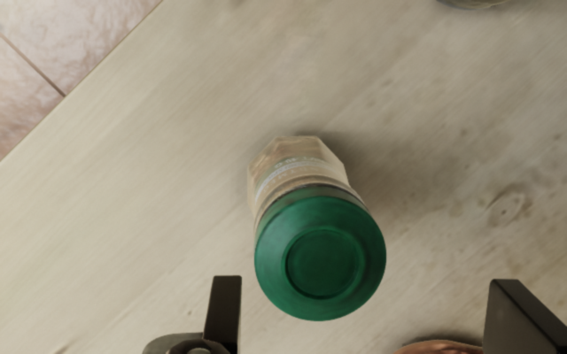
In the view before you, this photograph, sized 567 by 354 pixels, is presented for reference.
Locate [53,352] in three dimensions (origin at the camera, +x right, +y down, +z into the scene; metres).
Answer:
(-0.116, 0.089, 0.319)

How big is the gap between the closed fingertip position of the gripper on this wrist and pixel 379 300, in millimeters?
158

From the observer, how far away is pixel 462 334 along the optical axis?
33.0 centimetres

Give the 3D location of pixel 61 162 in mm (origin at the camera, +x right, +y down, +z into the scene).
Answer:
(-104, -7, 297)

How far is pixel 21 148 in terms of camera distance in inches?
11.57

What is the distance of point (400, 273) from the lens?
0.320 meters

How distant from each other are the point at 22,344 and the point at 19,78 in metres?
0.972

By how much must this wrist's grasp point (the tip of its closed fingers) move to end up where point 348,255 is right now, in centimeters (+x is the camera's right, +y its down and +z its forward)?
(-0.1, -0.9, 2.2)

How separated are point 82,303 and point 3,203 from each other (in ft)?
0.203

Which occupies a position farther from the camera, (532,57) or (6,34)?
(6,34)

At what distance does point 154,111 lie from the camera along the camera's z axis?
294 millimetres

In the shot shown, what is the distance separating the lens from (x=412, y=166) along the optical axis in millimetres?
307

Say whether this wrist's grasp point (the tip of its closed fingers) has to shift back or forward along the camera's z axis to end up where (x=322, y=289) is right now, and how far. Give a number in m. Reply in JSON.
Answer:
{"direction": "forward", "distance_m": 0.024}

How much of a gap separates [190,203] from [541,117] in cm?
17.5

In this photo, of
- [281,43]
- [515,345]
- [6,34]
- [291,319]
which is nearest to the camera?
[515,345]

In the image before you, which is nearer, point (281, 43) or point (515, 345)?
point (515, 345)

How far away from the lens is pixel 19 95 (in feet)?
3.888

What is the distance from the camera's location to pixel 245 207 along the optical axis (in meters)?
0.307

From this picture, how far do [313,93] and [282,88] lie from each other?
0.048 ft

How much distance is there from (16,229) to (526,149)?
0.819 ft

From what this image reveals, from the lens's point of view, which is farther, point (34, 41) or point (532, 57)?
point (34, 41)

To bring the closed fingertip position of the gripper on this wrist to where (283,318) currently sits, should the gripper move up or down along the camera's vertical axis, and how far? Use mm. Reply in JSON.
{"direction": "down", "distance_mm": 39}

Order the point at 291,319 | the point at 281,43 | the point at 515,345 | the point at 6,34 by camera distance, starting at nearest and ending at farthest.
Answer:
the point at 515,345 → the point at 281,43 → the point at 291,319 → the point at 6,34

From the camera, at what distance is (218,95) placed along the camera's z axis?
0.963 feet

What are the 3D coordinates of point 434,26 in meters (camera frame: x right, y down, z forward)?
(0.070, -0.070, 0.292)

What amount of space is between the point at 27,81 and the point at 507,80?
3.495 ft

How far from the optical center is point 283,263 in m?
0.190
